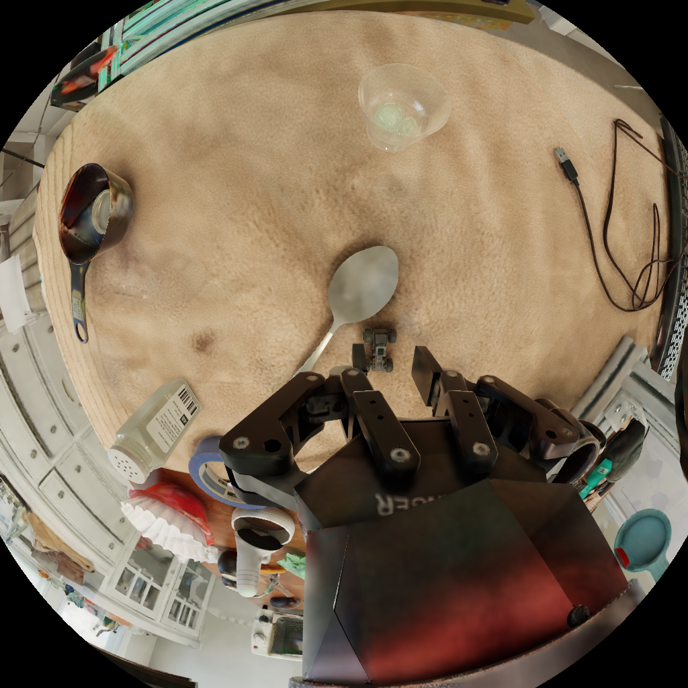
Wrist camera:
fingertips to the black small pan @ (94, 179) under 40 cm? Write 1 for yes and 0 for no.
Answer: 1
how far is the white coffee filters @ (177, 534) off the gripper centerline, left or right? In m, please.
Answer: left: 0.300 m
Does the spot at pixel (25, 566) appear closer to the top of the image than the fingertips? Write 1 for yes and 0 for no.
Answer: 0
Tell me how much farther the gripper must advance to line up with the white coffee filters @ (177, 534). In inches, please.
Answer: 0.6 in
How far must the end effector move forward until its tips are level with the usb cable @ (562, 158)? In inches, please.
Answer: 1.6 in
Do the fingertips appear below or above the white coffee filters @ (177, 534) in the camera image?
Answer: above
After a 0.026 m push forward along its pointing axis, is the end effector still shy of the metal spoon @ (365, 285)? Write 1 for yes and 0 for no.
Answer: 1
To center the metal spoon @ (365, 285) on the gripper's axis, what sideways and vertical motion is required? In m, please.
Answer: left: 0.012 m, then up: 0.039 m
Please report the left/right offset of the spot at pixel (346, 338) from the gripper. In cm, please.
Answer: left: 2.6 cm
